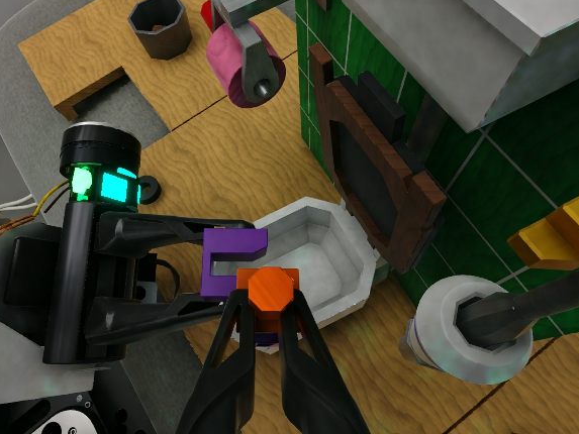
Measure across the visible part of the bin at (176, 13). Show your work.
Physical size ≈ 5.2 cm
Edges: (138, 38), (186, 14)
Size in pixels = √((186 − 138)² + (38 − 14)²) = 54 px
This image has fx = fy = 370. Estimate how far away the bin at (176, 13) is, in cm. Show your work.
Distance from the camera = focal length × physical size / size in pixels = 370 × 5.2 / 54 = 35.6 cm
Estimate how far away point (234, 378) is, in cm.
6.6
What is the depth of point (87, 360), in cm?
16.4
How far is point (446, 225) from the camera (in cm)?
16.3
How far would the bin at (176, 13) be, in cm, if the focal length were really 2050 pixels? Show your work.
Distance from the camera = focal length × physical size / size in pixels = 2050 × 5.2 / 54 = 197.4 cm
